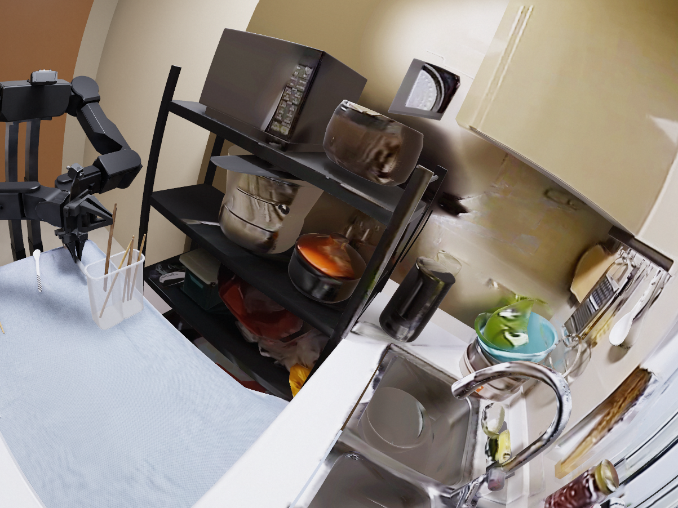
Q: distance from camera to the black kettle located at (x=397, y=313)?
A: 37.4 inches.
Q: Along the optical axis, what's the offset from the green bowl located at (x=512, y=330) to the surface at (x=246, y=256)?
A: 8.7 inches.
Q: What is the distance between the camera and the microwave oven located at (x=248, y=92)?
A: 31.7 inches.
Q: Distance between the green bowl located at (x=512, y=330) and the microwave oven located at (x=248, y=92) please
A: 40.9 inches.
